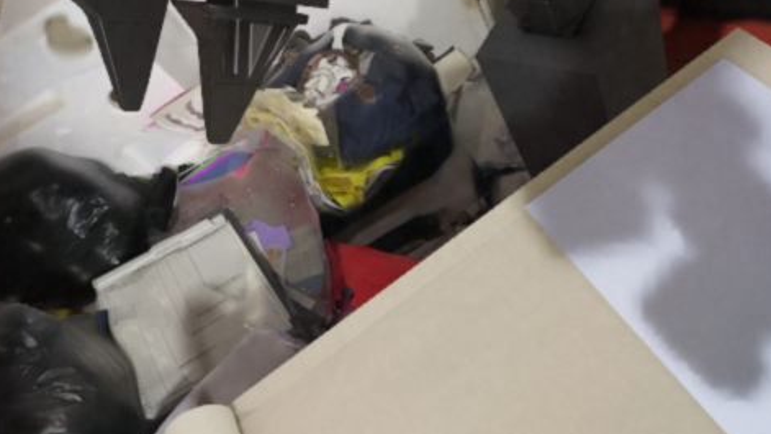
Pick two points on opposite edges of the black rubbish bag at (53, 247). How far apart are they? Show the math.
True size ~ 29.1 cm
Opposite edges: (53, 149), (53, 302)
Size in pixels = 302 - 149 = 153 px
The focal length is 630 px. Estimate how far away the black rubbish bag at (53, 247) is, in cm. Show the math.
Distance from the camera = focal length * true size / size in pixels = 630 * 29.1 / 153 = 119.8 cm
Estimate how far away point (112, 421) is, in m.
0.849
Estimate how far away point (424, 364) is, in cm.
52.5
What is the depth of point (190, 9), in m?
0.277
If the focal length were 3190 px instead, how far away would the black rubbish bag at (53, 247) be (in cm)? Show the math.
Distance from the camera = focal length * true size / size in pixels = 3190 * 29.1 / 153 = 606.7 cm
